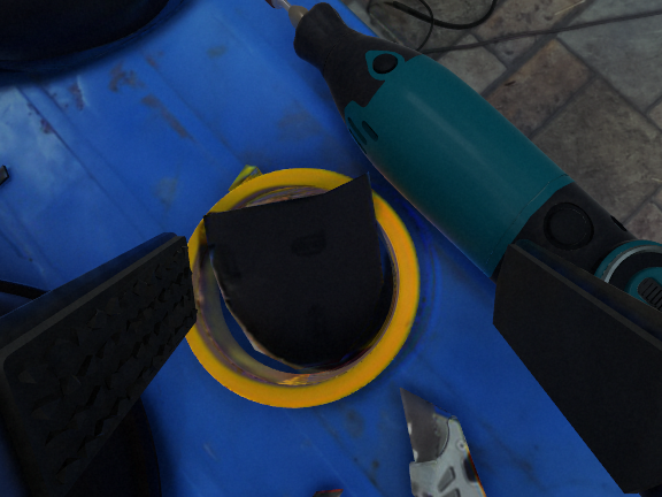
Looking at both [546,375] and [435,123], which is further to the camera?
[435,123]

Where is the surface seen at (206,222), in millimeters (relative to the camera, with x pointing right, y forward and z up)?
(-49, 140, 10)

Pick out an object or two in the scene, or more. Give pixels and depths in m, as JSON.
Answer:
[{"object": "folding utility knife", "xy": [446, 450], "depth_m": 0.136}, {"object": "yellow tape roll", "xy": [261, 379], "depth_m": 0.137}]

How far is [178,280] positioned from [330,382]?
77 mm

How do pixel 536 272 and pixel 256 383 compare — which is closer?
pixel 536 272

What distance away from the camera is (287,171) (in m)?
0.150

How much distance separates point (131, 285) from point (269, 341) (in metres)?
0.096

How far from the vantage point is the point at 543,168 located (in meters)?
0.112

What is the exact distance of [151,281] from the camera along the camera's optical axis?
72mm

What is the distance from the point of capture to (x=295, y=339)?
0.154 m

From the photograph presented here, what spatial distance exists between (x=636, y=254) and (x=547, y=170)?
3.8 centimetres

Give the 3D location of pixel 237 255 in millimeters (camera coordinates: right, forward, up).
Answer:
(-39, 146, -3)

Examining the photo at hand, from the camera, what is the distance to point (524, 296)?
0.077 m

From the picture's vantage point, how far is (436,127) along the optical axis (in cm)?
11.6

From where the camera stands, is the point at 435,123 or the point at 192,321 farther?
the point at 435,123

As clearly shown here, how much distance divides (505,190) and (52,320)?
4.70 inches

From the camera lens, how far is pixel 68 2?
16.6cm

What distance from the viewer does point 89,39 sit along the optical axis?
0.182m
